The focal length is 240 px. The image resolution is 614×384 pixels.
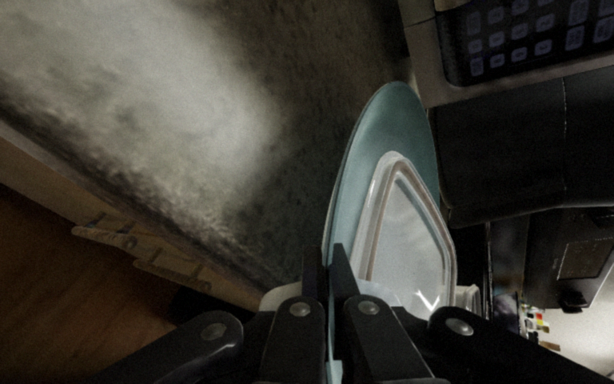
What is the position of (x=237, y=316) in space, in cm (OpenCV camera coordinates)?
(-19.4, 34.8, 68.4)

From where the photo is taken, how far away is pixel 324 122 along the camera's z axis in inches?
6.25

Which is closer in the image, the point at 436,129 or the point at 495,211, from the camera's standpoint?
the point at 495,211

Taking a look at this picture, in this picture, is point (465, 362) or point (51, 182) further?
point (51, 182)

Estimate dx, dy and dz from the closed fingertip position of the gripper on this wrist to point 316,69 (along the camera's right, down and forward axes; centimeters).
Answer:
(-0.1, -10.9, 4.9)

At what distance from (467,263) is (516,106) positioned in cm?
30.6

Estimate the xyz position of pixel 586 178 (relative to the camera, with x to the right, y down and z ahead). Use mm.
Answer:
(381, -18, 333)

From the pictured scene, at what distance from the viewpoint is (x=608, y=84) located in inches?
10.94

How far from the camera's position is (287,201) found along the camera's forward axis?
0.13 metres

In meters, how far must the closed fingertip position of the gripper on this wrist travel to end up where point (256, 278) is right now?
0.03

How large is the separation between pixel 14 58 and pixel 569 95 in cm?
46.2

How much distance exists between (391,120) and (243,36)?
107 millimetres

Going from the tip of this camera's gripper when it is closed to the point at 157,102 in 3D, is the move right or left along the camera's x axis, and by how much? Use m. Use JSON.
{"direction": "left", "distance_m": 0.055}

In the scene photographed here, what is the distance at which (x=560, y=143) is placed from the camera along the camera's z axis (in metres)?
0.31

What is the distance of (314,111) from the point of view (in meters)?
0.15

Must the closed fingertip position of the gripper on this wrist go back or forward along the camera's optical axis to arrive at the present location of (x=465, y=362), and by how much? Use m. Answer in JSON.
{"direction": "back", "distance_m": 0.058}

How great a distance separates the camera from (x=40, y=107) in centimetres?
5.8

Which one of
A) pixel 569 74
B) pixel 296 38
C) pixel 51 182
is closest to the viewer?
pixel 296 38

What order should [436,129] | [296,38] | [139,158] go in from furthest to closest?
[436,129] > [296,38] > [139,158]

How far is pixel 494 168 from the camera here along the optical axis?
1.212 ft

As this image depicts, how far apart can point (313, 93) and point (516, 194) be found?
35.0 cm

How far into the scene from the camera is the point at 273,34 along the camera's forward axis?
0.12 m

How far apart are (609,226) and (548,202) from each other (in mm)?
385

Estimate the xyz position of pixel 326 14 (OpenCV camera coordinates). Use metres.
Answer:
(0.013, -0.122, 0.167)

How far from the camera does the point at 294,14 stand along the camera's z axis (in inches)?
5.47

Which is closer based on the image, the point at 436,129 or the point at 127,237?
the point at 127,237

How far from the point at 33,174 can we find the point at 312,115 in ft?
1.24
